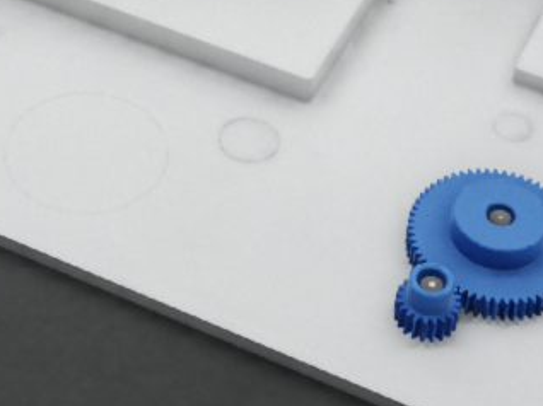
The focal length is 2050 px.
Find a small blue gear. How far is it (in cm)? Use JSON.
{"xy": [426, 313], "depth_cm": 69.6}
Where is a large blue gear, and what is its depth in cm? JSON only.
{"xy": [537, 275], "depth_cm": 71.1}
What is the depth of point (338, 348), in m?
0.700
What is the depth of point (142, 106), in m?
0.786
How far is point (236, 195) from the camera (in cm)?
75.2
